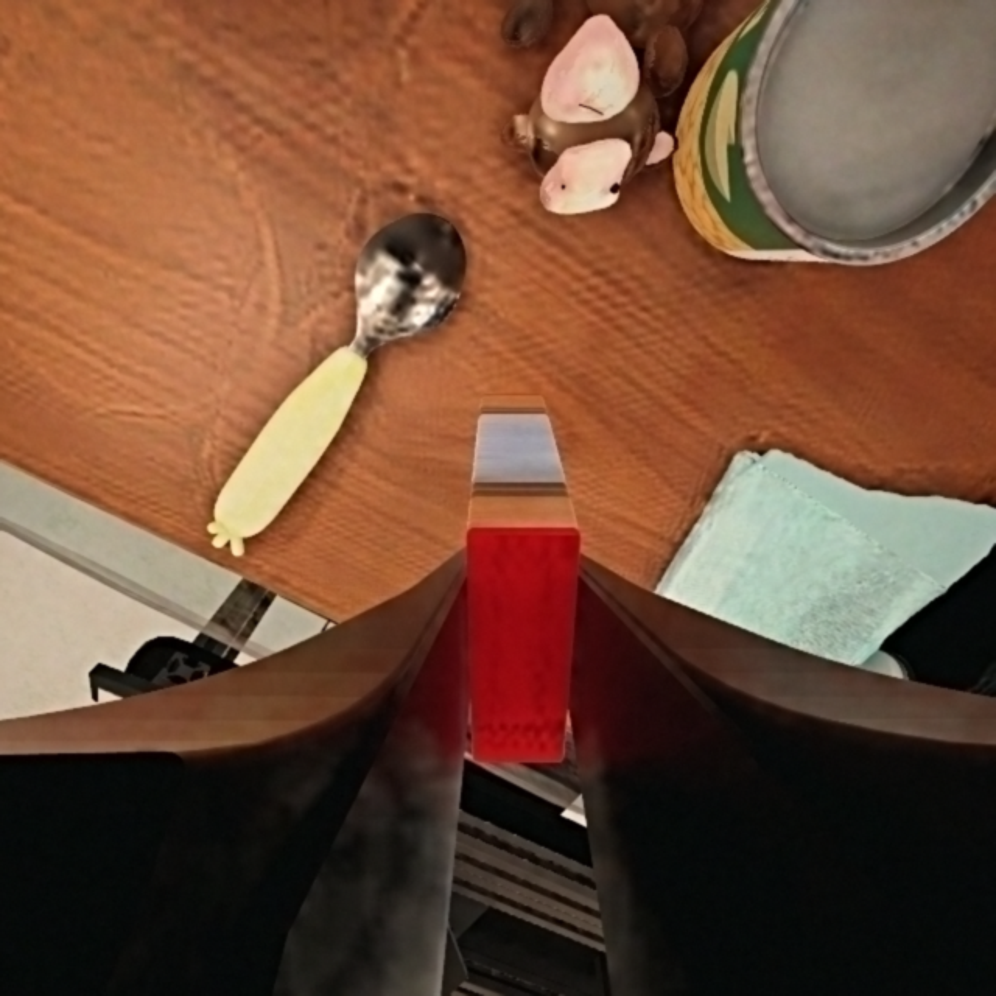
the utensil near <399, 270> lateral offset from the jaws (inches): left: 1.3
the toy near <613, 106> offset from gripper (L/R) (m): right: 0.026
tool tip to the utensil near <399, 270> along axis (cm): 10.0
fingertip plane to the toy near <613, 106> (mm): 98
